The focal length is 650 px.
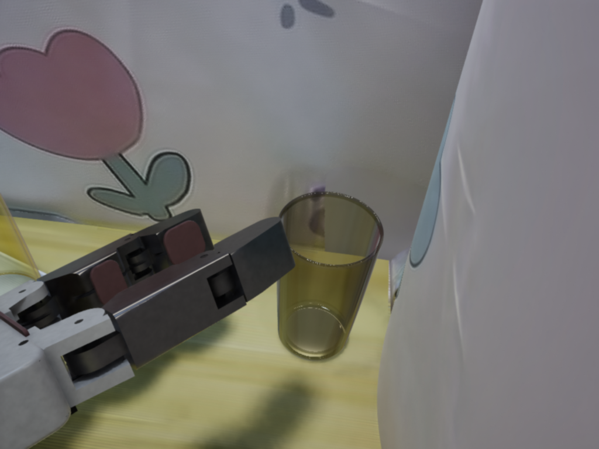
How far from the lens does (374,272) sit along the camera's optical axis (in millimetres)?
654

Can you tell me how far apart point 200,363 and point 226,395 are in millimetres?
38

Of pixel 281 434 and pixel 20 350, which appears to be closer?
pixel 20 350

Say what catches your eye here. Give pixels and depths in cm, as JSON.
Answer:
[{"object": "smoky grey cup", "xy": [352, 237], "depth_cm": 54.6}]

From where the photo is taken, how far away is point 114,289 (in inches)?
17.83

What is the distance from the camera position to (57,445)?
0.497m

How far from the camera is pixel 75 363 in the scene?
0.338m

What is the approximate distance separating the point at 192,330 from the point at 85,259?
13.0 centimetres

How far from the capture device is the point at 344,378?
562mm

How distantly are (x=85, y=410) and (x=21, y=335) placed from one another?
0.644ft

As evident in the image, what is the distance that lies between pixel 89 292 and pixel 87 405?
0.127 meters

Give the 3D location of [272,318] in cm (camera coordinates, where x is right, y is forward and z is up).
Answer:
(-2.5, 60.2, -8.7)

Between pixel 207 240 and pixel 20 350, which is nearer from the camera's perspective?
pixel 20 350

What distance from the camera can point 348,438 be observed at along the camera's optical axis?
52.3cm

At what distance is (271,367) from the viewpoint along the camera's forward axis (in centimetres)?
56.4

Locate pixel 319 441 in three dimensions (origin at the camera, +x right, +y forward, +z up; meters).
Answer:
(0.016, 0.519, -0.174)

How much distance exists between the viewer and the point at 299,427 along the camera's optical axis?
526 millimetres

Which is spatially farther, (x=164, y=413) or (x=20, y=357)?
(x=164, y=413)
